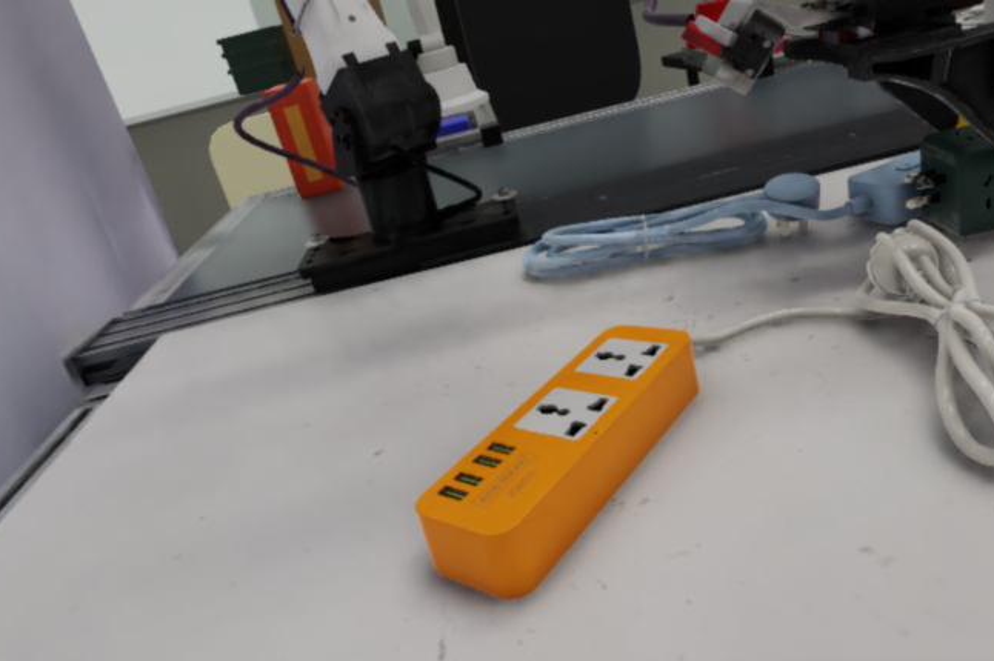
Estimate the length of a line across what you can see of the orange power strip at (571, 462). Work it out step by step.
Real size ~ 5.9 cm
Edge pixels: (520, 406), (607, 502)
Size in pixels = sqrt((607 - 520)**2 + (502 - 406)**2) = 130 px
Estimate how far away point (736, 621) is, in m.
0.255
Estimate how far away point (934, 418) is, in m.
0.326
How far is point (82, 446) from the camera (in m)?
0.497
